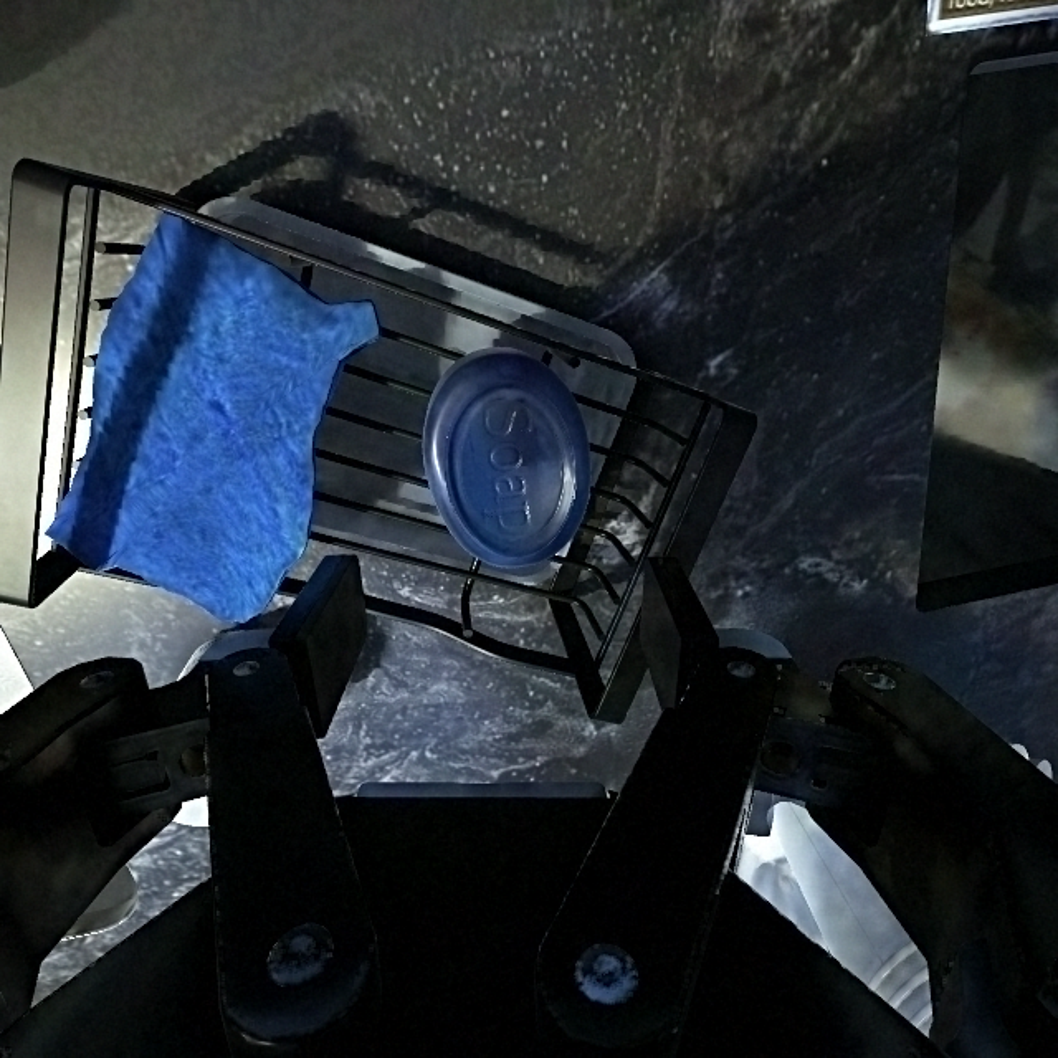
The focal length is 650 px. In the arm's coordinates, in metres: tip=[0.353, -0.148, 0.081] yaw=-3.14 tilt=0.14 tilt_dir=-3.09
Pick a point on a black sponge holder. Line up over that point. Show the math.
Black sponge holder: pixel (19, 475)
Spot straight below the gripper: (483, 493)
Offset right in the image ≈ -0.116 m
Offset up in the image ≈ 0.020 m
Image right, in the arm's axes = (cos(yaw), sin(yaw)) = (cos(-3.14), sin(-3.14)) = (-1.000, -0.002)
Image up, in the arm's axes = (-sin(yaw), cos(yaw)) = (0.002, -1.000)
Move = offset right × image right + offset up × image up = -0.116 × (-1.000, -0.002) + 0.020 × (0.002, -1.000) = (0.116, -0.020) m
New position = tip + move = (0.353, -0.148) + (0.116, -0.020) = (0.469, -0.168) m
Distance to move = √(0.116² + (-0.020)²) = 0.118 m
Already lined up (within 0.02 m)? 0.118 ≥ 0.02, so no
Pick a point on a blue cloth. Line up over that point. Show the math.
Blue cloth: pixel (233, 509)
Spot straight below the gripper: (483, 493)
Offset right in the image ≈ -0.074 m
Offset up in the image ≈ 0.001 m
Image right, in the arm's axes = (cos(yaw), sin(yaw)) = (cos(-3.14), sin(-3.14)) = (-1.000, -0.002)
Image up, in the arm's axes = (-sin(yaw), cos(yaw)) = (0.002, -1.000)
Move = offset right × image right + offset up × image up = -0.074 × (-1.000, -0.002) + 0.001 × (0.002, -1.000) = (0.074, -0.001) m
New position = tip + move = (0.353, -0.148) + (0.074, -0.001) = (0.427, -0.149) m
Distance to move = √(0.074² + (-0.001)²) = 0.074 m
Already lined up (within 0.02 m)? 0.074 ≥ 0.02, so no
